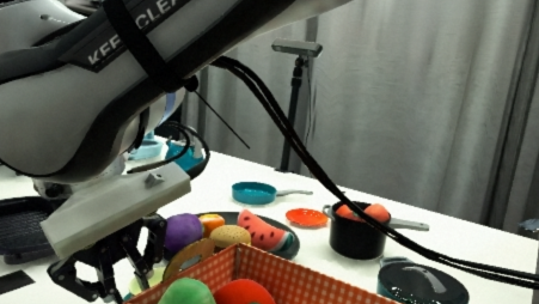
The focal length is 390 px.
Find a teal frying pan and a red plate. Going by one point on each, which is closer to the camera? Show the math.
Teal frying pan: pixel (252, 192), depth ~ 103.7 cm
Red plate: pixel (306, 214), depth ~ 91.4 cm
Comparison: 91.4 < 103.7
Answer: red plate
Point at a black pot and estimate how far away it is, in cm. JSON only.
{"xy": [353, 238], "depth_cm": 70.6}
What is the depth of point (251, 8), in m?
0.223
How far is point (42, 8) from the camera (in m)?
0.331
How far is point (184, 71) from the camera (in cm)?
24.0
